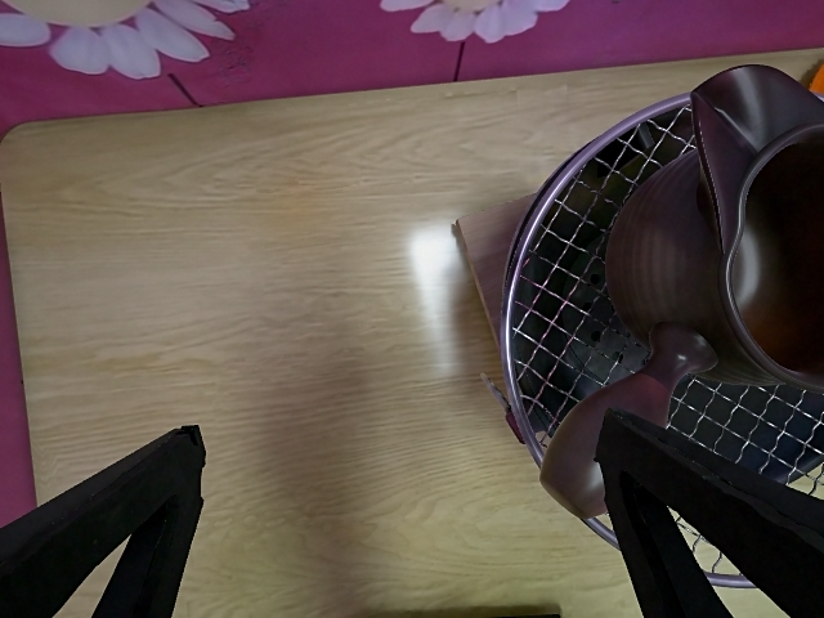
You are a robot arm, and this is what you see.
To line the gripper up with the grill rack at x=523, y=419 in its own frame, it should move 6.3 centimetres right and 8.1 centimetres down.
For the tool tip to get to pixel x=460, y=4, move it 5.1 centimetres right, 11.9 centimetres up and 30.2 centimetres forward.
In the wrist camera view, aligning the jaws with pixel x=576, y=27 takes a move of 15.2 centimetres right and 10.8 centimetres up.
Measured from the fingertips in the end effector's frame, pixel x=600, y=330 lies 14.9 centimetres right, 9.0 centimetres down and 18.6 centimetres forward.
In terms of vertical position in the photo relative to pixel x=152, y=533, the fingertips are further up.
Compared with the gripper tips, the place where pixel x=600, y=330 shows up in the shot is higher.
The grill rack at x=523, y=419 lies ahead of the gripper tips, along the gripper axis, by 8.9 centimetres.
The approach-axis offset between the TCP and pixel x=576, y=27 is 33.8 centimetres.
